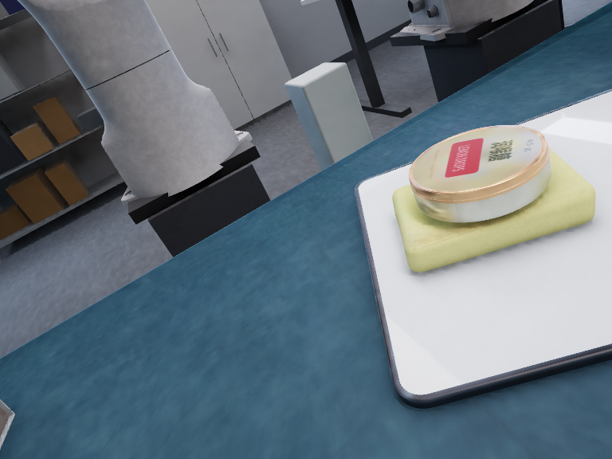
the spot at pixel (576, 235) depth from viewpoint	223 millimetres.
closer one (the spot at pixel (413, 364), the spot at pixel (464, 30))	The spot at pixel (413, 364).
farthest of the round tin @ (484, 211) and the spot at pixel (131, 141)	The spot at pixel (131, 141).
